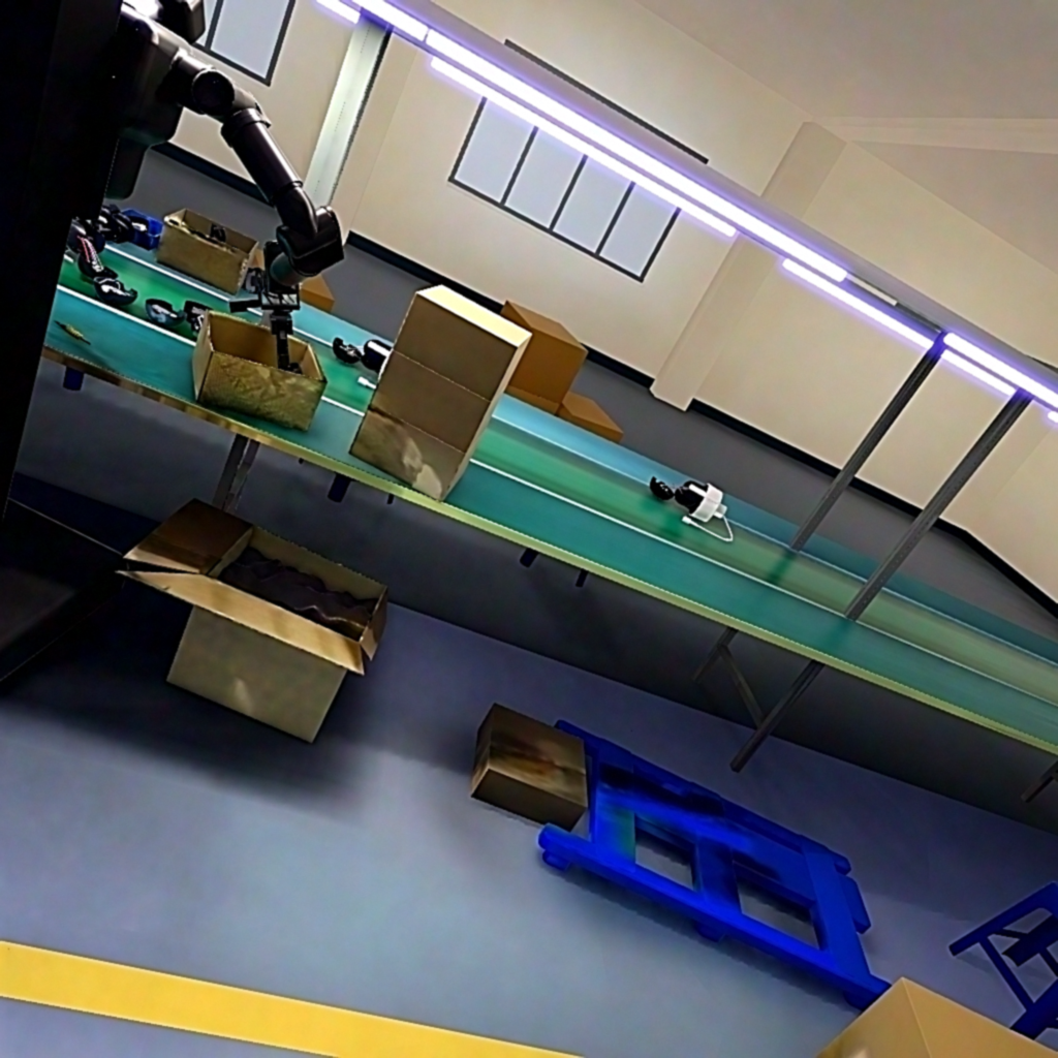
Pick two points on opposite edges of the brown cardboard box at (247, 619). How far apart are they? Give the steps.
Physical size ≈ 59.4 cm
Edges: (143, 572), (363, 673)
Apparent size = √((363 − 143)² + (673 − 572)²) = 242 px
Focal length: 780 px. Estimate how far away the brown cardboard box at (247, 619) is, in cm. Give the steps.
Depth = focal length × physical size / apparent size = 780 × 59.4 / 242 = 191.5 cm
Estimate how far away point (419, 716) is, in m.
2.547
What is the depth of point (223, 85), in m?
1.565
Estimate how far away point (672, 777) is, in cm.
274.5
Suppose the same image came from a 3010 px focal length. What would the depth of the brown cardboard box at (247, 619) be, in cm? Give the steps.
Depth = focal length × physical size / apparent size = 3010 × 59.4 / 242 = 738.8 cm
